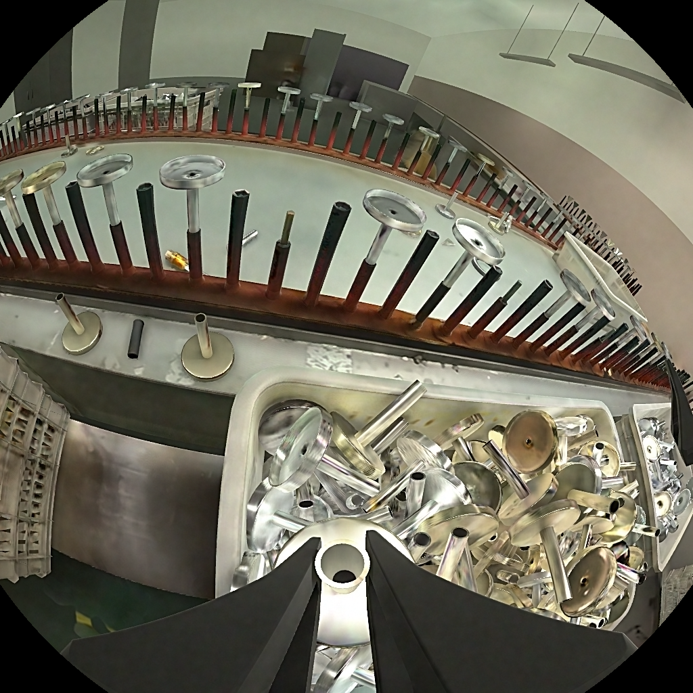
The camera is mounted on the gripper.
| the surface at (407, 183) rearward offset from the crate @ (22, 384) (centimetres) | 59 |
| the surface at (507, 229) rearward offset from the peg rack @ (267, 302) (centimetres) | 52 |
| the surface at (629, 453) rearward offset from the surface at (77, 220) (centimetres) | 12 |
